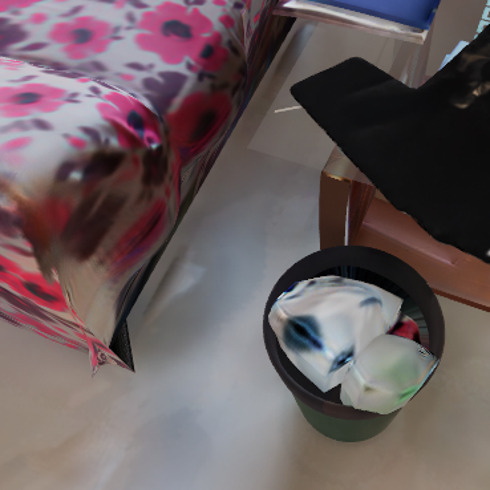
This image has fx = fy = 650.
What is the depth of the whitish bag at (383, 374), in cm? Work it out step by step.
Real span ≈ 9.2 cm
Edges: (357, 355), (412, 396)
Span in pixels = √((412 - 357)² + (396 - 355)²) = 69 px
Depth = focal length × real span / span in pixels = 650 × 9.2 / 69 = 86.7 cm
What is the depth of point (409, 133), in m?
0.938
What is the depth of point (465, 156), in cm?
91.0
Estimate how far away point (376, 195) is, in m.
1.276
